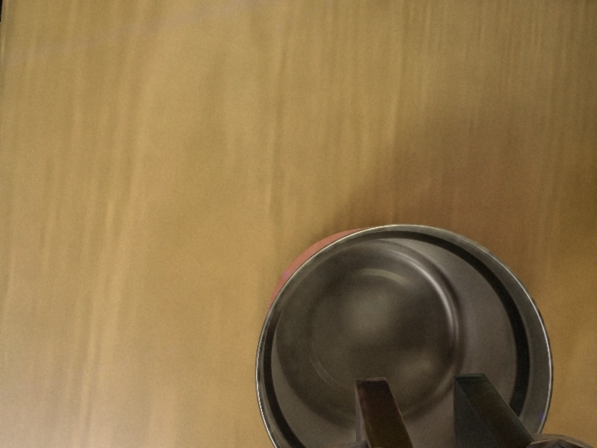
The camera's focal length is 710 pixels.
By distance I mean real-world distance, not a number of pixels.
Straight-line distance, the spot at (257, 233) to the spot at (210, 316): 4.0cm.
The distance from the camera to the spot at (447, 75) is 29.8cm.
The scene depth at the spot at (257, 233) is 29.6cm.
